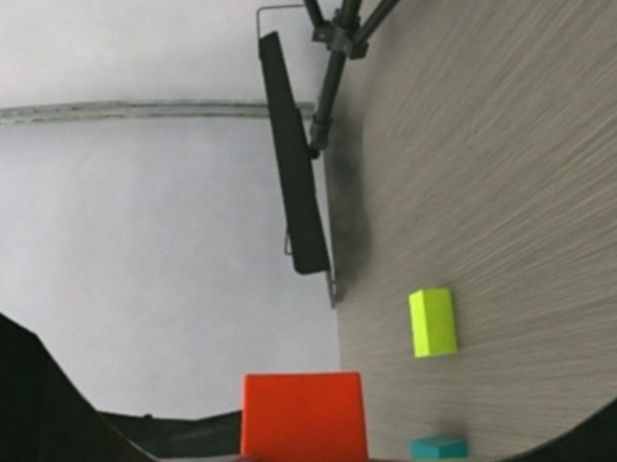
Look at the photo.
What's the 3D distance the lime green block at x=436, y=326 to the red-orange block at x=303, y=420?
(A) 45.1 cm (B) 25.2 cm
B
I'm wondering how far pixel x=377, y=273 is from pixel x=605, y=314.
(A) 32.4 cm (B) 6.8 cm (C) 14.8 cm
A
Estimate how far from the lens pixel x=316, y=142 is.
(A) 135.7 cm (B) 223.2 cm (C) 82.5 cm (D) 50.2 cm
D
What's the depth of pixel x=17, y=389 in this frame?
1.7 cm
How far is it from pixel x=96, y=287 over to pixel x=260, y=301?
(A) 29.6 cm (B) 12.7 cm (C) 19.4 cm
A
